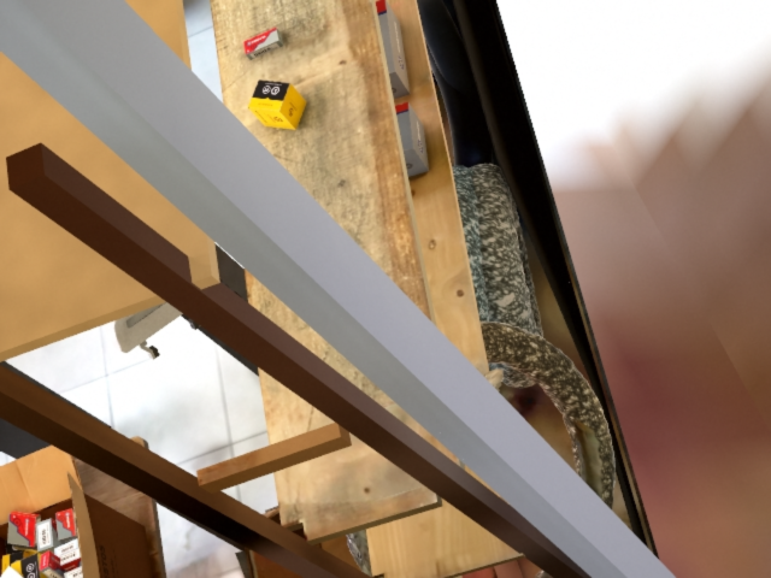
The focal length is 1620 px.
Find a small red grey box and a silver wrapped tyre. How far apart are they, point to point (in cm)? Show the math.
Small red grey box: pixel (252, 47), depth ≈ 317.1 cm
Silver wrapped tyre: pixel (540, 353), depth ≈ 352.5 cm
Difference across the image ≈ 85.4 cm
Depth difference = 352.5 - 317.1 = 35.4 cm
Straight-line distance = √(difference across the image² + depth difference²) = √(85.4² + 35.4²) = 92.4 cm
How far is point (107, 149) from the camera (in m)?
2.034
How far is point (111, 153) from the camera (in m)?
2.030
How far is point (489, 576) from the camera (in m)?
3.556
